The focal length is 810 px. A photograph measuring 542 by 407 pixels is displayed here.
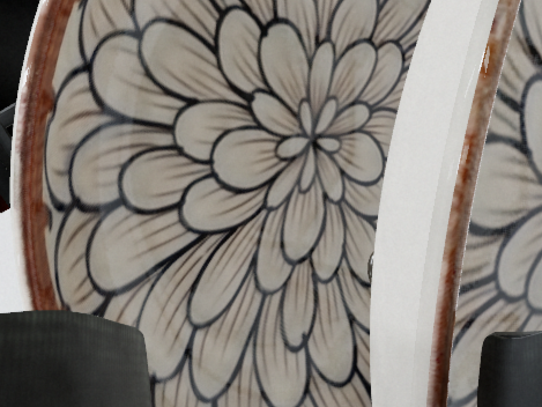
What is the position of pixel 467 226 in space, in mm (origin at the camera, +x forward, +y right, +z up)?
(73, 18, -2)

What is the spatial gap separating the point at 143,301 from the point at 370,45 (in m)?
0.102

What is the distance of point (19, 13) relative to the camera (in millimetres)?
238

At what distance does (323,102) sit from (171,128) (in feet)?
0.171

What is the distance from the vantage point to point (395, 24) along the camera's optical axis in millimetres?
245

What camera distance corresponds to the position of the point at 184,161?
20.1cm

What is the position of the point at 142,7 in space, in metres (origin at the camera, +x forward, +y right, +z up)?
(0.181, -0.029, 0.044)

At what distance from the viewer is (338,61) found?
0.758ft

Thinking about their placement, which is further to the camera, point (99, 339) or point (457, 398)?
point (457, 398)

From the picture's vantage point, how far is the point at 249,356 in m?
0.228

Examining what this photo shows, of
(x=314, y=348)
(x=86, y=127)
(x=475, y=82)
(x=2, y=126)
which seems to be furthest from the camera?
(x=314, y=348)

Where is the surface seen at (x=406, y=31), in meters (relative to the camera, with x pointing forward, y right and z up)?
(0.249, 0.042, 0.054)

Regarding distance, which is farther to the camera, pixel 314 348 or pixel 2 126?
pixel 314 348

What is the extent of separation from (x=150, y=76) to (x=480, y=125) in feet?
0.424

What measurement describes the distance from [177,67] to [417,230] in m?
0.128

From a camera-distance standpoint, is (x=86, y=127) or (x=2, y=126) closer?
(x=86, y=127)

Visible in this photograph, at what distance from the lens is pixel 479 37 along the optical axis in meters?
0.072

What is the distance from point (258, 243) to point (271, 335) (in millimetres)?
29

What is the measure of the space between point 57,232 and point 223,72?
0.065 metres

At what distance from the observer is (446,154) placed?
2.86 inches

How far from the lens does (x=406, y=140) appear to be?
0.288ft

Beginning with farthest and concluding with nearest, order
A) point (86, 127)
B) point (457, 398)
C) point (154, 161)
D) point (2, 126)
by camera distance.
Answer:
point (2, 126) > point (154, 161) > point (86, 127) > point (457, 398)

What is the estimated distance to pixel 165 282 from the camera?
0.204 meters
